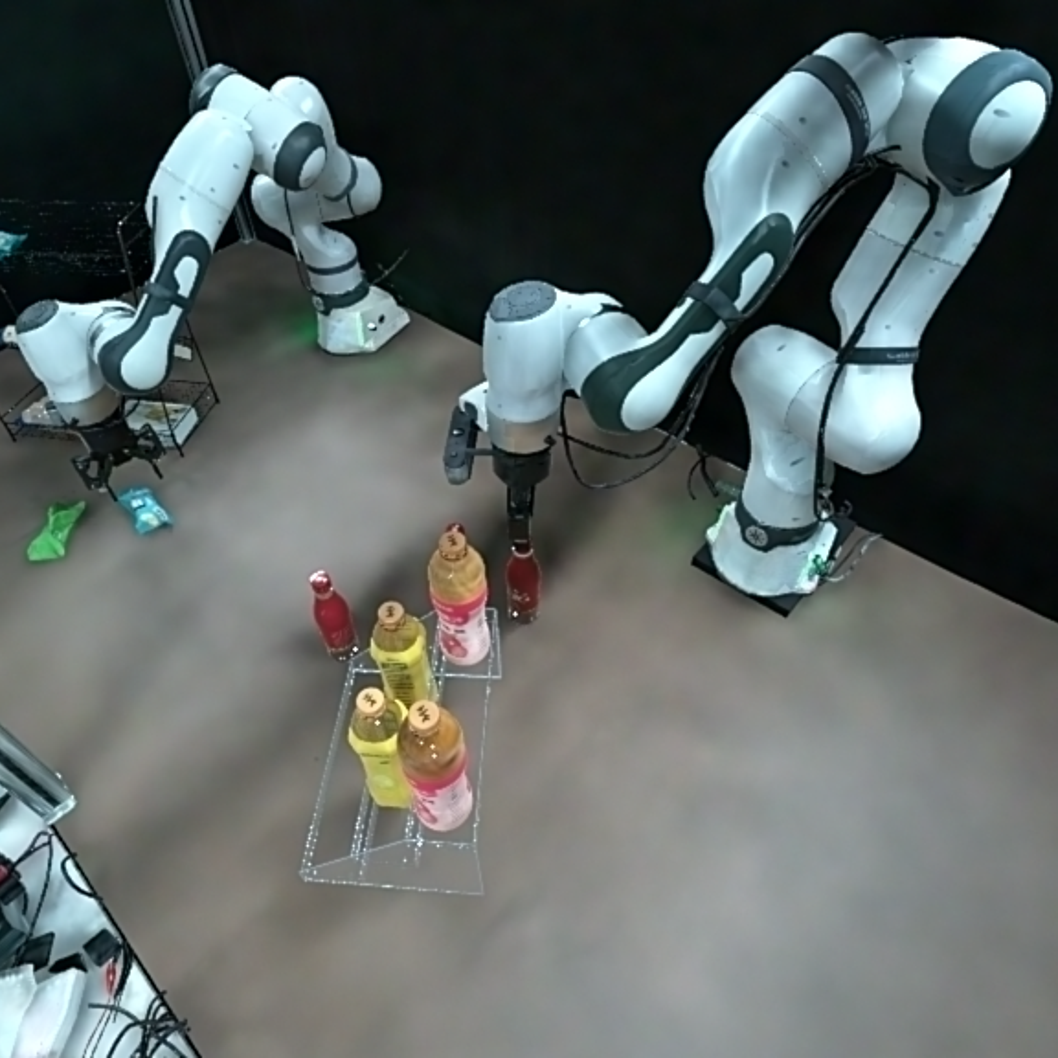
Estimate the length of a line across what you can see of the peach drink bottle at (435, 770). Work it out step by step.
True span ≈ 5.9 cm
Endpoints: (406, 777), (466, 764)
Apparent span = √((466 - 406)² + (777 - 764)²) = 61 px
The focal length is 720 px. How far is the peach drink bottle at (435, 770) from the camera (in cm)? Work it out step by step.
Distance = focal length · true span / apparent span = 720 · 5.9 / 61 = 69.6 cm
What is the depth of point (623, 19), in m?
1.028
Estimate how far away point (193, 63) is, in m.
1.754
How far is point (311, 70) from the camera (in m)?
1.544
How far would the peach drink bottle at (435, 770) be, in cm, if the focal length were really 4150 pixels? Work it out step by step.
Distance = focal length · true span / apparent span = 4150 · 5.9 / 61 = 401.4 cm
